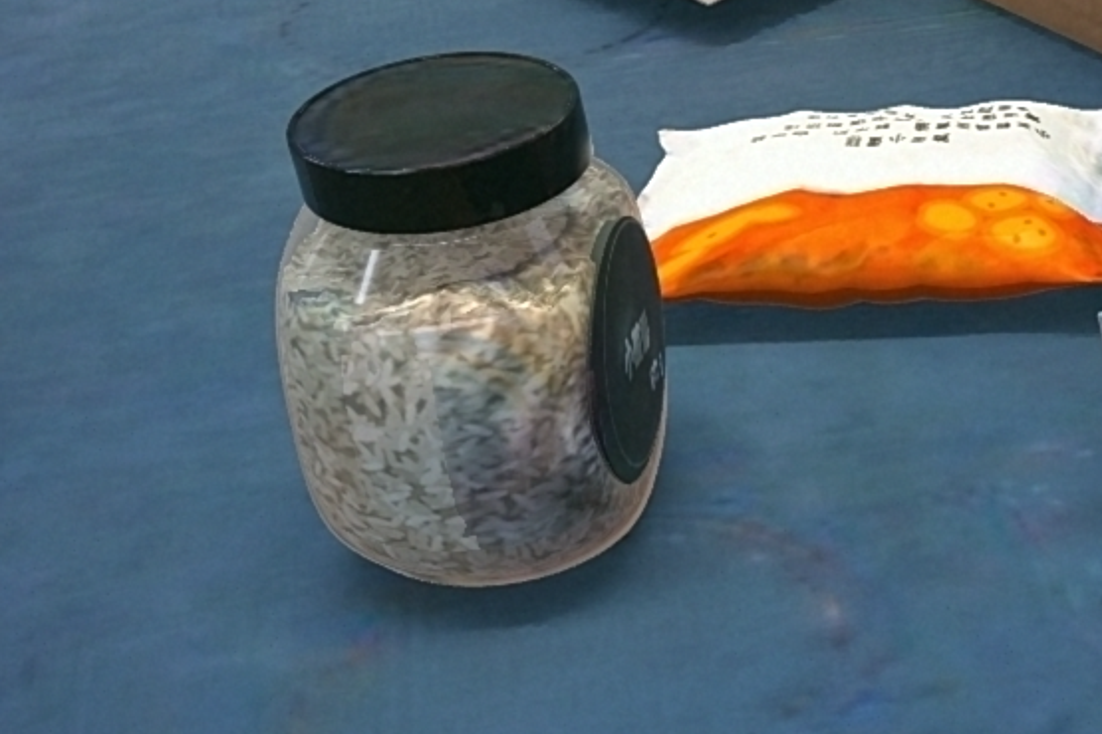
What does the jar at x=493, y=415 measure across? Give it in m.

It measures about 0.09 m.

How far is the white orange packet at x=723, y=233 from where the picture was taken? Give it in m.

0.78 m from the camera.

